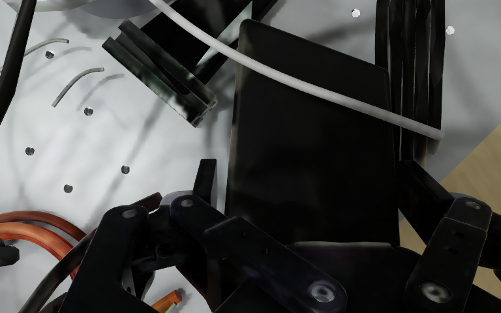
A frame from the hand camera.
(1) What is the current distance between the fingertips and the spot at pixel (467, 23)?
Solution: 133 mm.
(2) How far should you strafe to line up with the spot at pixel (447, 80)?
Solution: Right: 89 mm.
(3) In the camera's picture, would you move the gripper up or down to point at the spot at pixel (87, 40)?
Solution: Up.
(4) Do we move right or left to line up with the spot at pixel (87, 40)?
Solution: Left.
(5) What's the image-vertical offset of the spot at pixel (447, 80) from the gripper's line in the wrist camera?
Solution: Up: 37 mm.
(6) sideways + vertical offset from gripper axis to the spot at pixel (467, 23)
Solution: Right: 101 mm, then up: 67 mm.
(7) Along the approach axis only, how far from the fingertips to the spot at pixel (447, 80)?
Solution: 38 mm.
